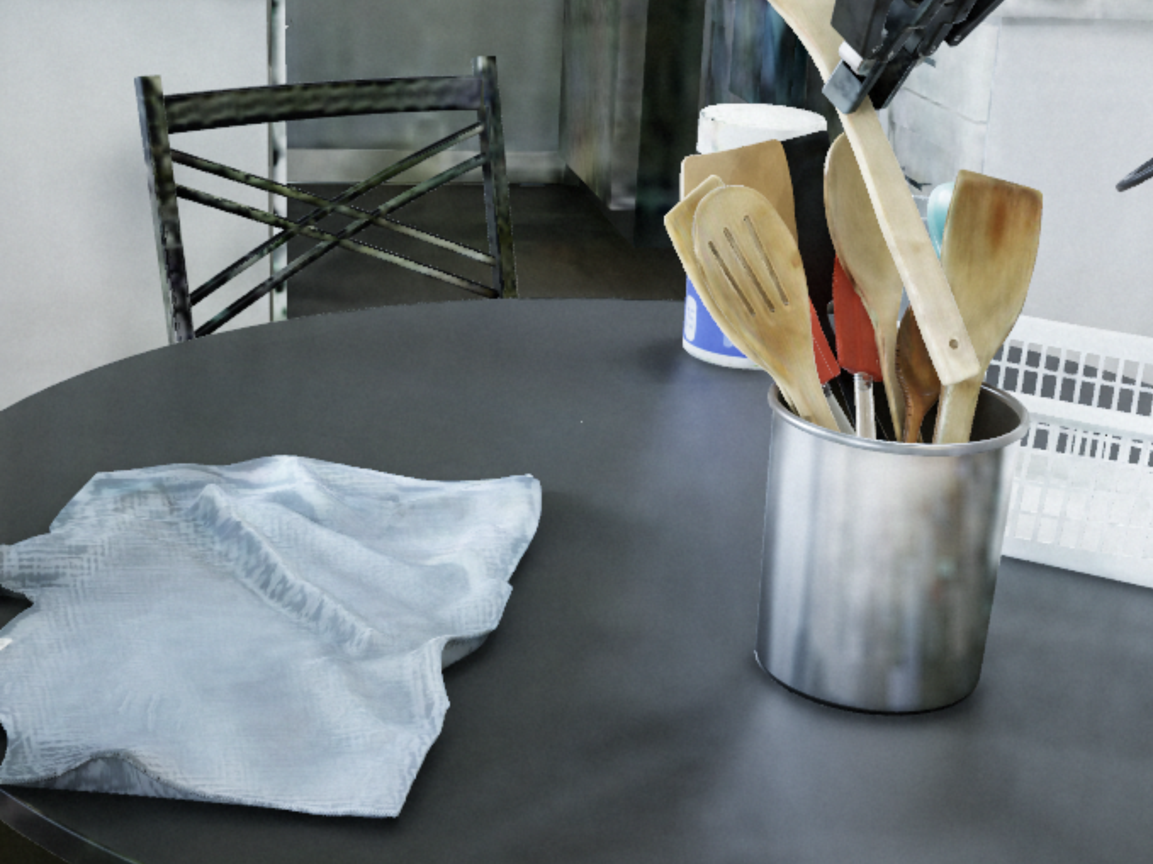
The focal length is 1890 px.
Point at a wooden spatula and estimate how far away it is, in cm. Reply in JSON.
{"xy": [681, 224], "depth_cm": 97.9}
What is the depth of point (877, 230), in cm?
108.8
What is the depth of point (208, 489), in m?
1.223
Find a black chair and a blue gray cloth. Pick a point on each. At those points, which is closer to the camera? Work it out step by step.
Black chair: at (174, 287), depth ≈ 201.9 cm
Blue gray cloth: at (151, 622), depth ≈ 107.1 cm
Depths: 107.1 < 201.9
Closer: blue gray cloth
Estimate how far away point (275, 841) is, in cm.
88.2
